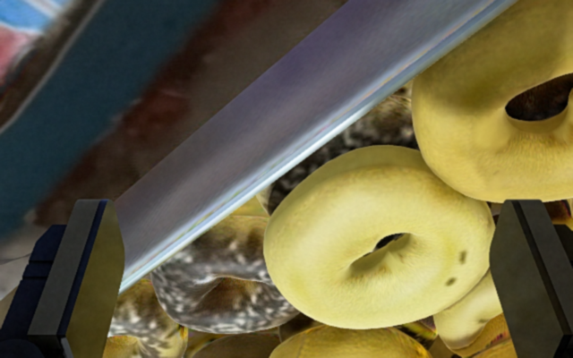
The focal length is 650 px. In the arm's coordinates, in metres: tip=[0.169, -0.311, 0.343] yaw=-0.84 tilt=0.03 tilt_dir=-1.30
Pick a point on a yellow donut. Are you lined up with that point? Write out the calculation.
Yellow donut: pixel (445, 237)
Spot straight below the gripper: above the image
Offset right in the image ≈ 0.050 m
Offset up in the image ≈ -0.055 m
Image right, in the arm's axes = (cos(yaw), sin(yaw)) = (cos(-0.84), sin(-0.84)) = (0.667, -0.745)
Image up, in the arm's axes = (-sin(yaw), cos(yaw)) = (0.745, 0.667)
Move = offset right · image right + offset up · image up = 0.050 · (0.667, -0.745) + (-0.055) · (0.745, 0.667) = (-0.008, -0.074) m
Target = tip + move = (0.169, -0.311) + (-0.008, -0.074) = (0.161, -0.385) m
Distance to move = √((-0.008)² + (-0.074)²) = 0.074 m
Lined up (within 0.02 m)? 0.074 ≥ 0.02, so no
